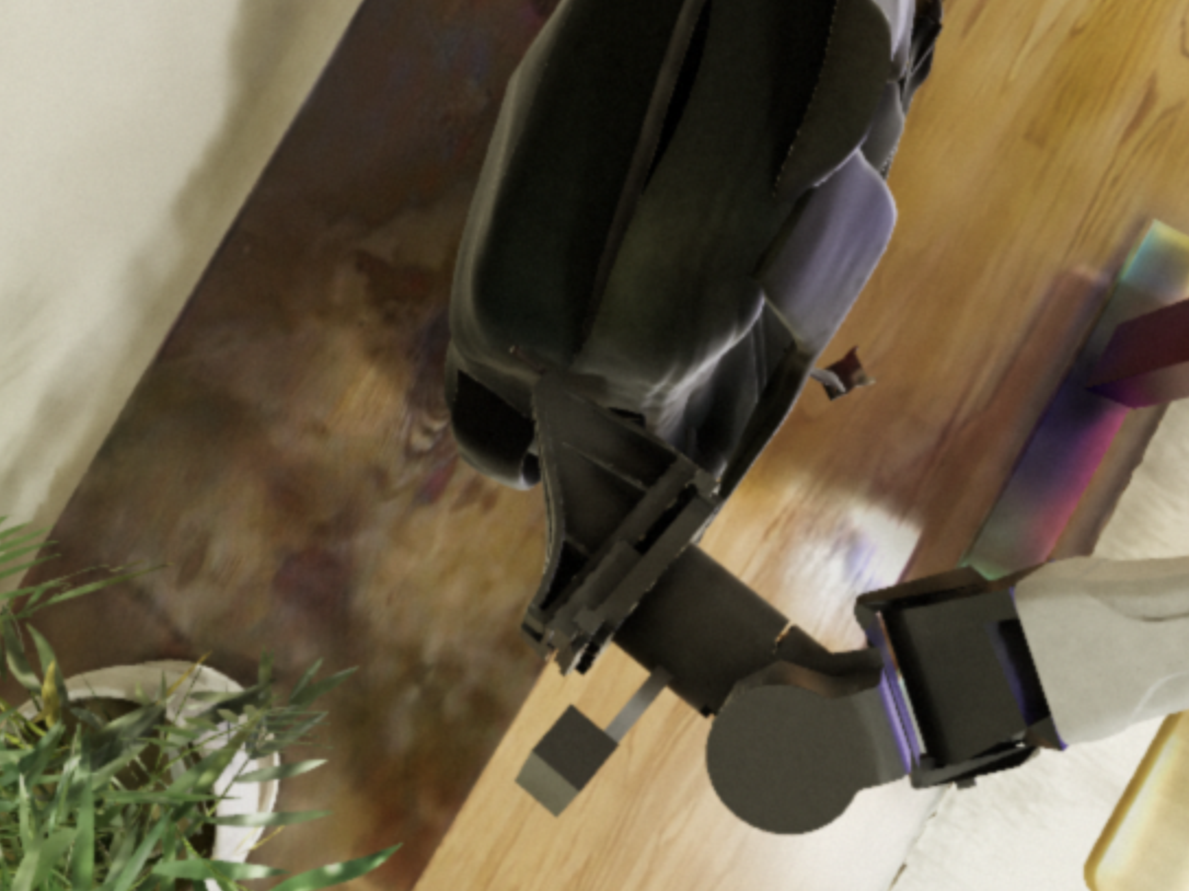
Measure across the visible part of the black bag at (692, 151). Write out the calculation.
Actual size ≈ 18.7 cm
Edge pixels: (506, 95), (895, 213)
Size in pixels = √((895 - 506)² + (213 - 95)²) = 407 px
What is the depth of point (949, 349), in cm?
174.9
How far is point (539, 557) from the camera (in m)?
1.028
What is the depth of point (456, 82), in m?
1.041
